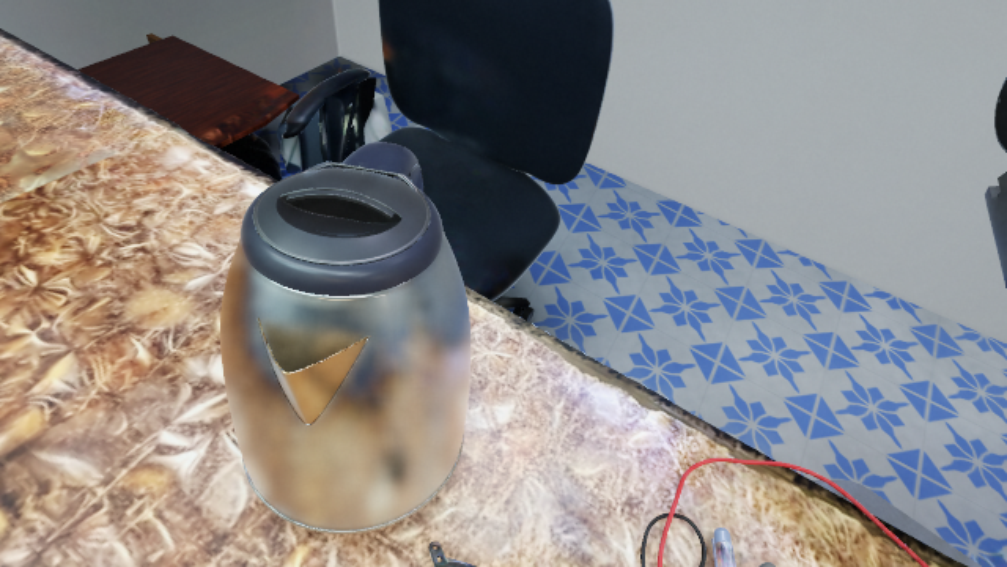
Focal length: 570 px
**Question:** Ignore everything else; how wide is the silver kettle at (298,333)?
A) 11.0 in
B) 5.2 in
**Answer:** B)

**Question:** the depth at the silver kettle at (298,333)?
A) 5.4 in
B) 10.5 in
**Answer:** B)

